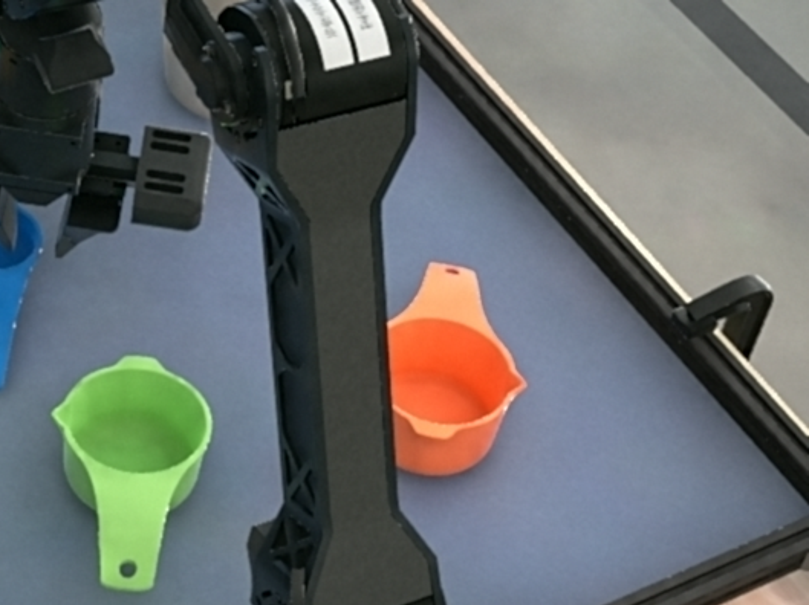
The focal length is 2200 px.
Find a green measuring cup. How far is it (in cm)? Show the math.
Location: (142, 466)
Edge pixels: (75, 492), (204, 451)
Span in the image = sqrt((204 - 75)^2 + (492 - 451)^2) = 135 px
True span ≈ 7.6 cm
Distance from the camera = focal length * true span / span in the image = 2200 * 7.6 / 135 = 123.9 cm
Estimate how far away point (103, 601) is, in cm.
115.4
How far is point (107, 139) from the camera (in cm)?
123.0
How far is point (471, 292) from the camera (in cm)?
128.4
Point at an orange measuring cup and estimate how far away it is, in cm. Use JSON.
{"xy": [454, 368], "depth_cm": 128.3}
